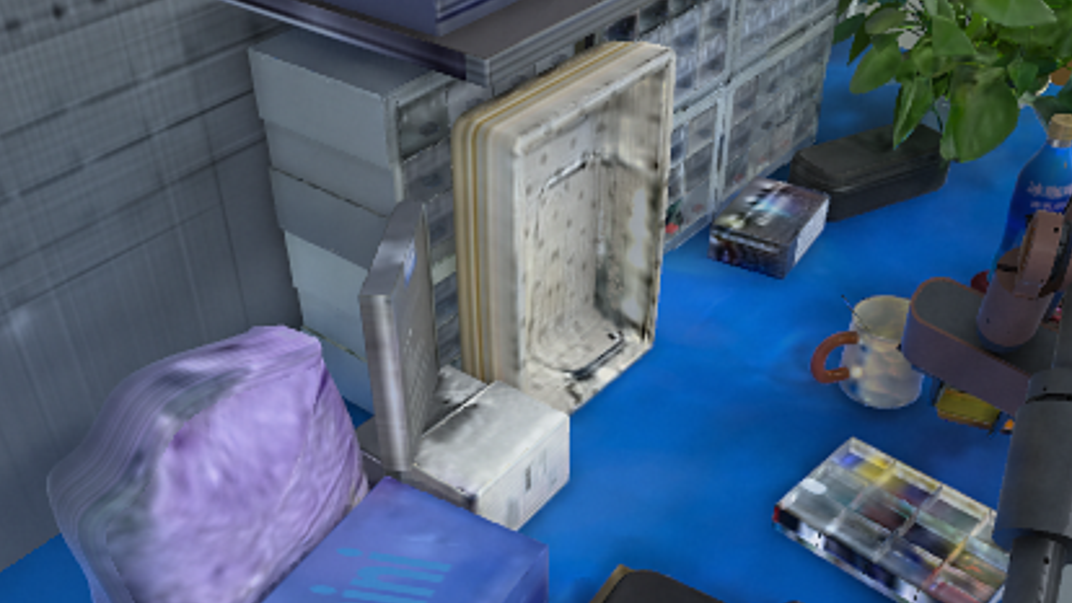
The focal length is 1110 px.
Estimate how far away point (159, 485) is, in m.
0.787
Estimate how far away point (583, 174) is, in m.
1.153
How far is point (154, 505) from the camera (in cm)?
78.4
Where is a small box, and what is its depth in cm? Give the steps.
Position in the image: (749, 223)
Edges: (720, 212), (815, 239)
Span in the image = √((815 - 720)² + (239 - 212)²) = 99 px
Physical span ≈ 12.6 cm
Distance = focal length · physical span / span in the image = 1110 · 12.6 / 99 = 141.3 cm
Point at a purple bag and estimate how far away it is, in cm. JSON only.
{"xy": [169, 562], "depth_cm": 82.2}
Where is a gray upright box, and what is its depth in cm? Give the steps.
Position in the image: (400, 298)
Edges: (390, 220), (410, 470)
Span in the image = √((410 - 390)² + (470 - 220)²) = 251 px
Physical span ≈ 21.9 cm
Distance = focal length · physical span / span in the image = 1110 · 21.9 / 251 = 96.8 cm
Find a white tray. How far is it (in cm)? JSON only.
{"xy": [573, 223], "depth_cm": 117.3}
